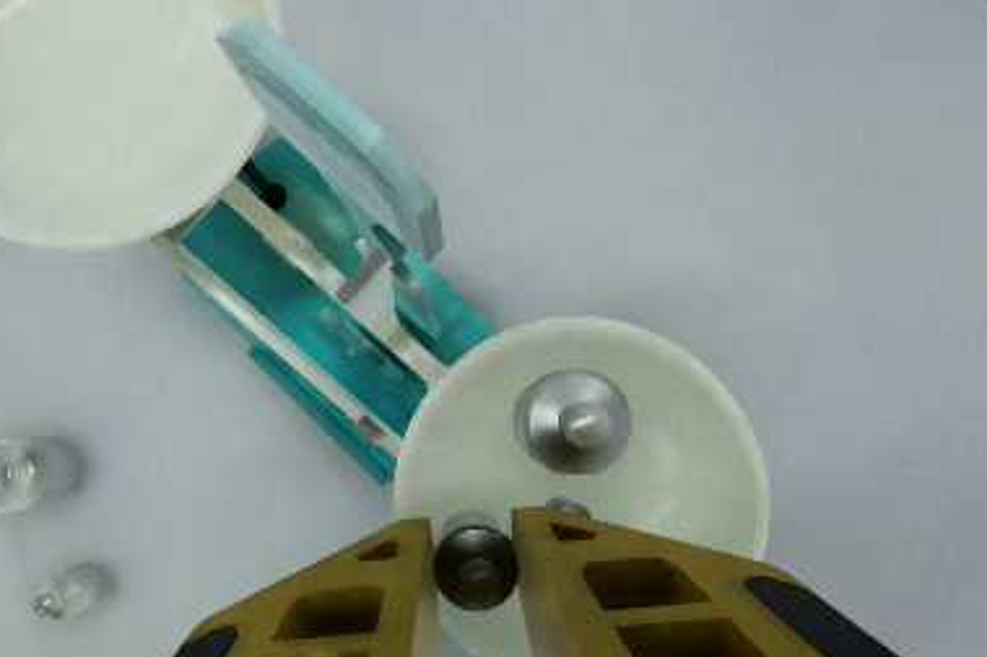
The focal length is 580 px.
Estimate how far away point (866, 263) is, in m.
0.191
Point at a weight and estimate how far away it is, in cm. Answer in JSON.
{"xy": [55, 598], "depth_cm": 18.0}
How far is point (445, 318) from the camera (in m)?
0.175
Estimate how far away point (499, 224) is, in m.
0.198
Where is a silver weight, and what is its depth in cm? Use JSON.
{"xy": [42, 471], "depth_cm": 18.2}
